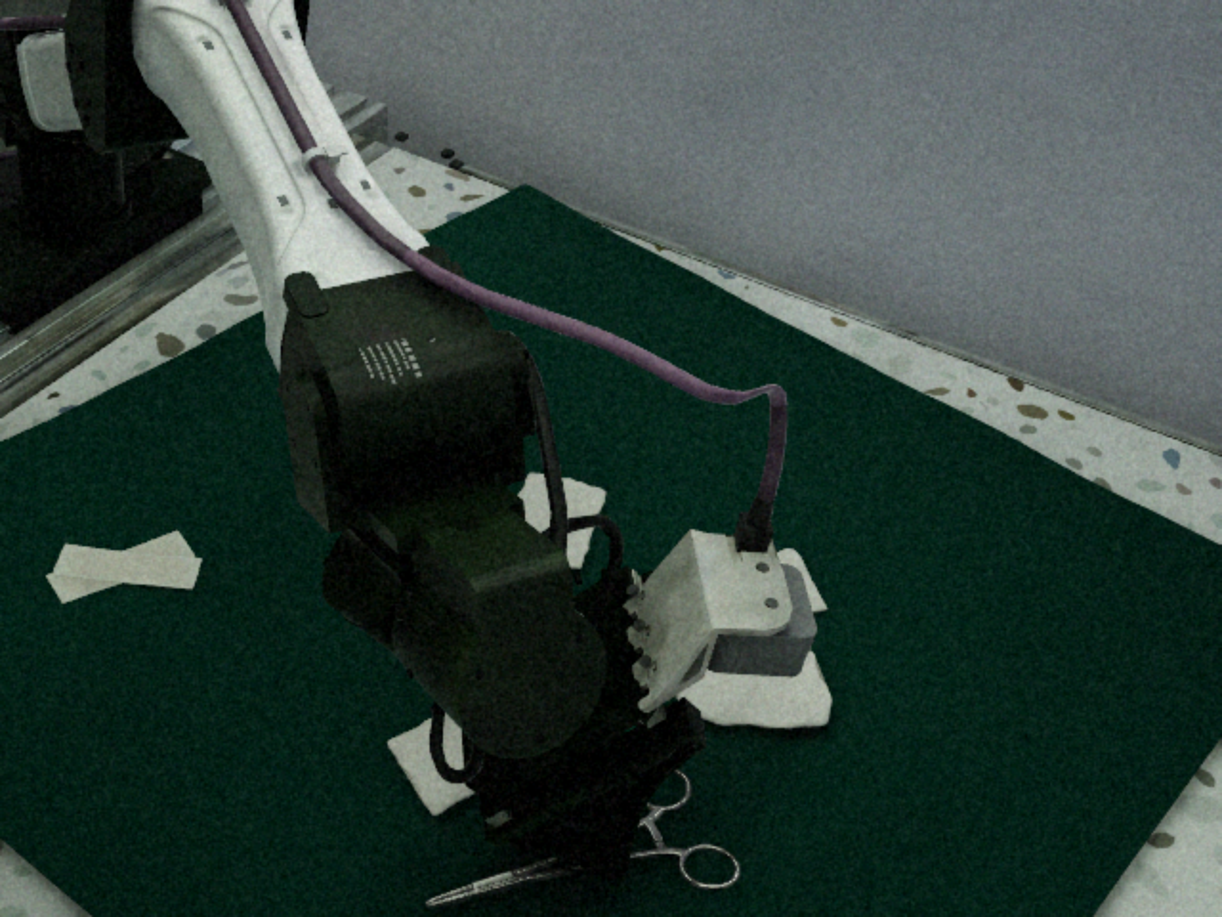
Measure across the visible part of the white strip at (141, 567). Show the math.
Real size ≈ 7.2 cm
Edge pixels: (59, 559), (198, 574)
Size in the image = √((198 − 59)² + (574 − 559)²) = 140 px
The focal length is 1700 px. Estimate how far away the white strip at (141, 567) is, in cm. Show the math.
Depth = focal length × real size / size in the image = 1700 × 7.2 / 140 = 87.4 cm
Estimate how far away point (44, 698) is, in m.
0.81
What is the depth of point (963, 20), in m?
1.04
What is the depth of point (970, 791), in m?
0.82
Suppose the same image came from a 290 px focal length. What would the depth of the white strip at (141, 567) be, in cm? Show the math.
Depth = focal length × real size / size in the image = 290 × 7.2 / 140 = 14.9 cm
